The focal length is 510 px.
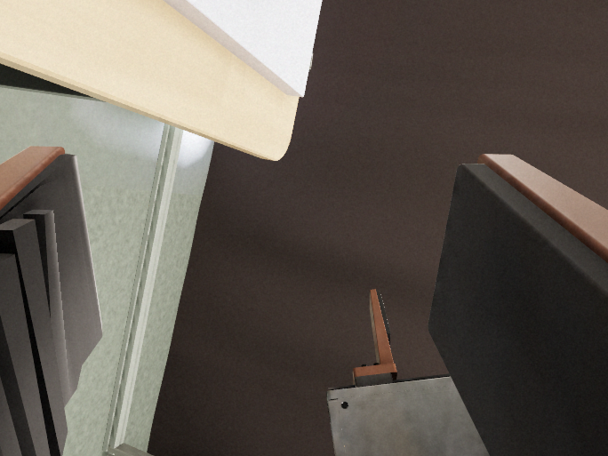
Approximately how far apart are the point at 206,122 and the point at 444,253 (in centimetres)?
34.9

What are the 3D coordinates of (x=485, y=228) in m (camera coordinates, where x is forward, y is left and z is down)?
(0.057, -0.019, 0.000)

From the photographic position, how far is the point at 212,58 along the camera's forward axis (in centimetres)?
38.2

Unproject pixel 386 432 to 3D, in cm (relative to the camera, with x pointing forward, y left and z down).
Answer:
(31.0, -4.7, 11.9)

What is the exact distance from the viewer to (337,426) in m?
0.314

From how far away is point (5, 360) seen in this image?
4.0cm

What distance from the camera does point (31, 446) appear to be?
4.5cm

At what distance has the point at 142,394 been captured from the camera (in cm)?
148.9

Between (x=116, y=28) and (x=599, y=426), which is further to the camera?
(x=116, y=28)

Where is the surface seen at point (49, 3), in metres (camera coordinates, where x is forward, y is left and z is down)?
(0.228, 0.120, -0.106)

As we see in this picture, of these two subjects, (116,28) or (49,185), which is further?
(116,28)

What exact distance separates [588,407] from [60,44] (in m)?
0.265

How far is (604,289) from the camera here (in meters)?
0.039

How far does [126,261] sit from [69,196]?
129.3 cm

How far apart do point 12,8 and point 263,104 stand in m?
0.296

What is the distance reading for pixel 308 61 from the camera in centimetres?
53.1

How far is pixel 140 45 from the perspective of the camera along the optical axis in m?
0.297

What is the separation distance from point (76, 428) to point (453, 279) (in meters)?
1.373

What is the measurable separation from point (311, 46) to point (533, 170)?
0.506 meters

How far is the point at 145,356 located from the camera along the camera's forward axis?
1459mm
